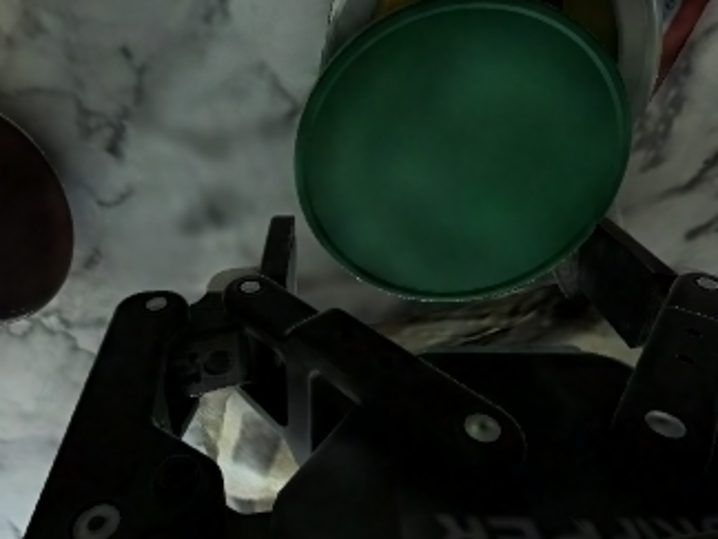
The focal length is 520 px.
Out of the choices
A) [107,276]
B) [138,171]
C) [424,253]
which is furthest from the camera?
[107,276]

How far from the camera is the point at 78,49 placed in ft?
0.583

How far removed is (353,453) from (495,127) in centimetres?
9.1

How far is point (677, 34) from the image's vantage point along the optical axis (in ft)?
0.586

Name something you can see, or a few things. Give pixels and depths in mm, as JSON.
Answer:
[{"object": "green lid", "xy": [530, 140], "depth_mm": 134}]

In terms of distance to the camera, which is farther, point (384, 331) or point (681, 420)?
point (384, 331)

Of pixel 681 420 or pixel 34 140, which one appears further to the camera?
pixel 34 140

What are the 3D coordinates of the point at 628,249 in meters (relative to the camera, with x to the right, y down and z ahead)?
(0.068, -0.006, 0.135)

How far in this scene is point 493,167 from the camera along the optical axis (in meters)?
0.138

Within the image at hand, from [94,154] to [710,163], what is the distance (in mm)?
251

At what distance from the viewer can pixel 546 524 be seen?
0.069 m

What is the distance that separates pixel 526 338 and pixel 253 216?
0.125 meters

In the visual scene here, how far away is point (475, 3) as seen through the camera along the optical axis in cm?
11.3

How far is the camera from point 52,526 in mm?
63

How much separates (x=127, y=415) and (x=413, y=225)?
9.3cm

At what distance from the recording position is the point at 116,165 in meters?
0.204

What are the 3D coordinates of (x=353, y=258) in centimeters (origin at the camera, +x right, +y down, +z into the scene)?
(-0.2, -0.4, 15.3)

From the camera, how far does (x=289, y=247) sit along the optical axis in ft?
0.430
